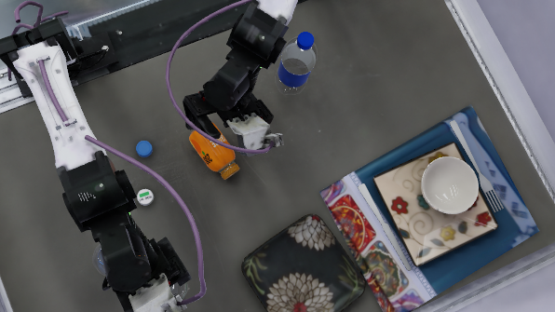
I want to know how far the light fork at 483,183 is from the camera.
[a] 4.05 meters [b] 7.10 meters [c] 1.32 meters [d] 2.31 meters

c

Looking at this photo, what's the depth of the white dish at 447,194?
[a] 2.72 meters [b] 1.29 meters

b

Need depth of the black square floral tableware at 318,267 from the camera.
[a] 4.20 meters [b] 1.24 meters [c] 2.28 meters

b

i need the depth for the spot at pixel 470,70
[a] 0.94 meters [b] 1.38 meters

b

